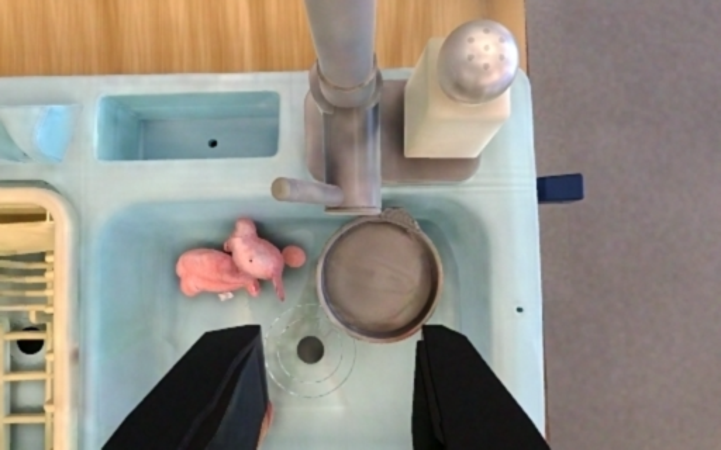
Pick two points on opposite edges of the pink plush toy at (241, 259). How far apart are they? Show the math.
Real size ≈ 7.7 cm
Endpoints: (180, 258), (305, 261)
Size in the image = √((305 − 180)² + (261 − 258)²) = 125 px
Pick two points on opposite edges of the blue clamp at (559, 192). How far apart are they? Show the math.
Real size ≈ 1.7 cm
Endpoints: (558, 175), (561, 203)
Size in the image = √((561 − 558)² + (203 − 175)²) = 28 px
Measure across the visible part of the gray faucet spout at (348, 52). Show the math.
Real size ≈ 1.8 cm
Endpoints: (317, 53), (374, 52)
Size in the image = √((374 − 317)² + (53 − 52)²) = 57 px
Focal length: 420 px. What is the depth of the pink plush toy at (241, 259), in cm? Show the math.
Depth = focal length × real size ÷ size in the image = 420 × 7.7 ÷ 125 = 25.9 cm
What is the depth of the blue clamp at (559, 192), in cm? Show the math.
Depth = focal length × real size ÷ size in the image = 420 × 1.7 ÷ 28 = 25.5 cm
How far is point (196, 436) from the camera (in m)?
0.068
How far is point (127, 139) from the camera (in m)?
0.243
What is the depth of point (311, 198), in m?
0.150
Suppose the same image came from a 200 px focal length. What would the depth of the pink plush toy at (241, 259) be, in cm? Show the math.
Depth = focal length × real size ÷ size in the image = 200 × 7.7 ÷ 125 = 12.3 cm
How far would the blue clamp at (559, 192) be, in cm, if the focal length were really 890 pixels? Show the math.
Depth = focal length × real size ÷ size in the image = 890 × 1.7 ÷ 28 = 54.0 cm
